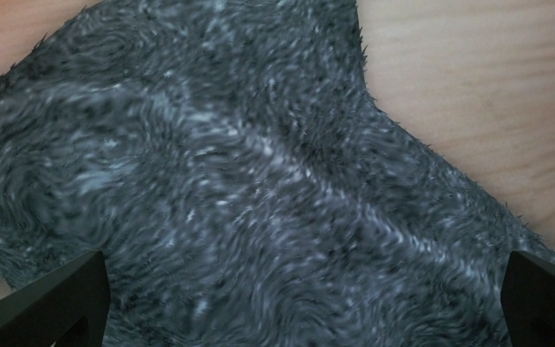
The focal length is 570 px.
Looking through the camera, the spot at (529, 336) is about 11.4 centimetres away.
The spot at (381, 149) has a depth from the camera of 15.0 centimetres.
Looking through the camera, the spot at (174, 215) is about 12.5 centimetres away.
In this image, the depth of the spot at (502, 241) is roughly 14.7 centimetres.
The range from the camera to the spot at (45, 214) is 12.7 centimetres.
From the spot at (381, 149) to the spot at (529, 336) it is 5.8 centimetres.
